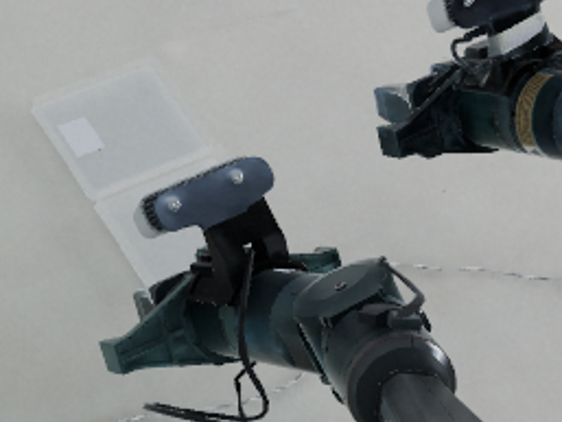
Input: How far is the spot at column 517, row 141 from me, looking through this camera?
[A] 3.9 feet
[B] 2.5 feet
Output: [A]
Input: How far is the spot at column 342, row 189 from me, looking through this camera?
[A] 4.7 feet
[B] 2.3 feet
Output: [A]
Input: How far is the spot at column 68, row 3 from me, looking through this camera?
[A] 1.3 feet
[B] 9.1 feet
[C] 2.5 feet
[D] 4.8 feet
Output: [D]
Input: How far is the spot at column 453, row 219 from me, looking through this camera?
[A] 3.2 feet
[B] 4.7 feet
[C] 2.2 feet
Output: [B]
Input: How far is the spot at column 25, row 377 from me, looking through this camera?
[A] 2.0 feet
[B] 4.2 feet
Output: [B]
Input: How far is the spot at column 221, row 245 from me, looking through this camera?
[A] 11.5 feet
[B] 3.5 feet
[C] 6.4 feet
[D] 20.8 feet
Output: [B]
